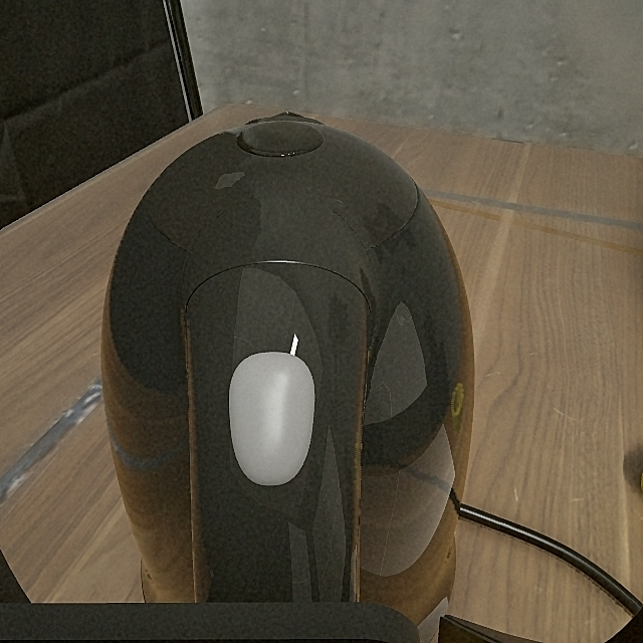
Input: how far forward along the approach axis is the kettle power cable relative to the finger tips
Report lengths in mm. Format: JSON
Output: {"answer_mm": 104}
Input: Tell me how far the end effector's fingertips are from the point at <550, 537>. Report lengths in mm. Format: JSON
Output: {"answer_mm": 211}
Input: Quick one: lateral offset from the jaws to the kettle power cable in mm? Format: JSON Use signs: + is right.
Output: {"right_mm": 153}
